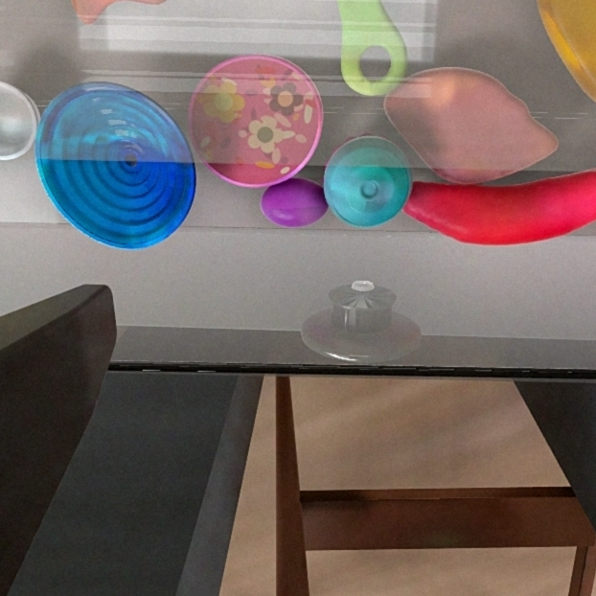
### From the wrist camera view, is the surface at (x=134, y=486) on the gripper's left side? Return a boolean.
True

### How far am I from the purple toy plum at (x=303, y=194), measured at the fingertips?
Roughly 13.9 cm.

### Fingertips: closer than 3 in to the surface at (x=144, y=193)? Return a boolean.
False

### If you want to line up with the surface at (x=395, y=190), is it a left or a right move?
Should be right.

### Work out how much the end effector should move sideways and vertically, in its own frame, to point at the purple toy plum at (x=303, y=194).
Move 1.9 cm to the left and 2.2 cm down.

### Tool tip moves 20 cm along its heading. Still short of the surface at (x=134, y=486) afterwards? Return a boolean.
True

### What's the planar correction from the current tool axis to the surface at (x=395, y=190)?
The in-plane displacement from the gripper axis to the surface at (x=395, y=190) amounts to 1.3 cm to the right and 1.5 cm down.

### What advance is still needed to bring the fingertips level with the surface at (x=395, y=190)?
12.0 cm in the pointing direction.

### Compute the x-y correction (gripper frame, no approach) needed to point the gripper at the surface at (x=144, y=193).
To center the surface at (x=144, y=193) on the tool axis, the gripper moves 7.6 cm to the left and 2.1 cm down.

